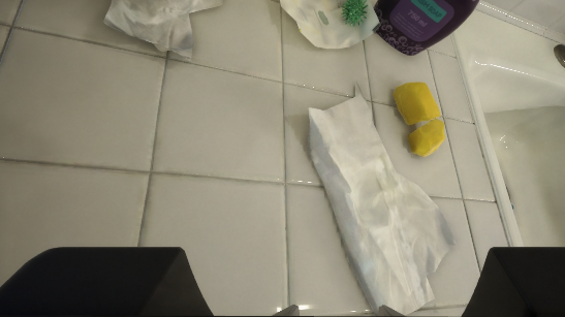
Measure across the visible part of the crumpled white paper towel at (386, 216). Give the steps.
Real span: about 21.3 cm
Endpoints: (333, 106), (427, 302)
Span in pixels = sqrt((427 - 333)^2 + (302 - 106)^2) = 217 px
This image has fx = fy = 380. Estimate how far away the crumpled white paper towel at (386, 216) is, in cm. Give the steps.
Distance from the camera = focal length * real span / span in pixels = 380 * 21.3 / 217 = 37.3 cm
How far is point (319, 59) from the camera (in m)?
0.430
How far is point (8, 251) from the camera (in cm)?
23.4
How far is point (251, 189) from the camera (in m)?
0.325
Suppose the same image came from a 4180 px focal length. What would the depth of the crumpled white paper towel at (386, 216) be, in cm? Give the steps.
Distance from the camera = focal length * real span / span in pixels = 4180 * 21.3 / 217 = 410.3 cm
